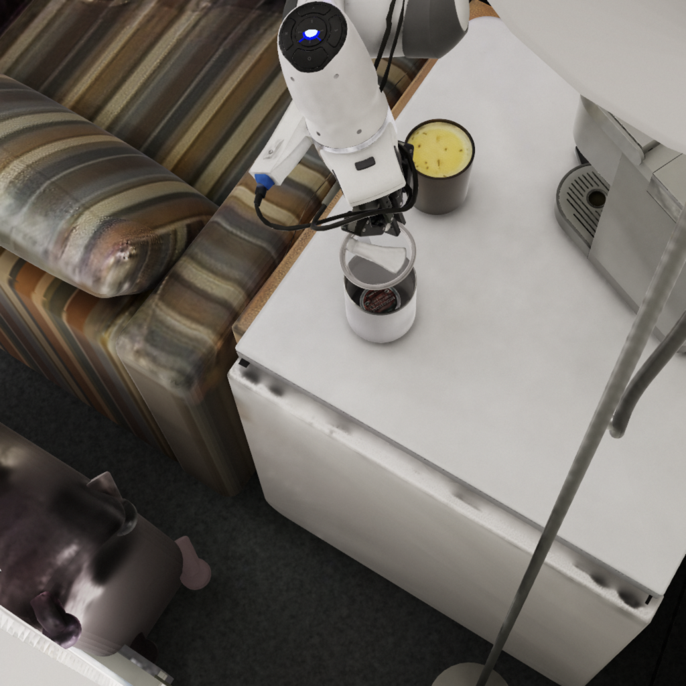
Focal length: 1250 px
Prompt: How far does the camera sit from pixel (664, 3)? Round it. Don't use digits.
Response: Forty-six centimetres

Prompt: What's the straight distance from pixel (622, 91) over to pixel (358, 143)? Round it. Don't use digits.
Response: Ninety-three centimetres

Prompt: Please report the distance between the lens and pixel (345, 208). Round it. Don't use digits.
Response: One hundred sixty-five centimetres

Prompt: I want to know how far pixel (622, 91) is from the camera. Round it. Don't use digits.
Response: Thirty-five centimetres

Prompt: By how much does the camera's distance to pixel (133, 138) exceed its distance to pixel (289, 303)? Round it. Don't use digits.
Response: Thirty-eight centimetres

Prompt: Report the depth value at pixel (500, 206). Round it. Don't use digits.
Response: One hundred sixty-four centimetres

Prompt: Length of the straight line joining pixel (345, 208) and pixel (133, 138)? Round it. Don't use digits.
Response: Forty-nine centimetres

Prompt: I'd like the distance from the camera to pixel (358, 143). Round it. Don't use digits.
Response: One hundred twenty-seven centimetres

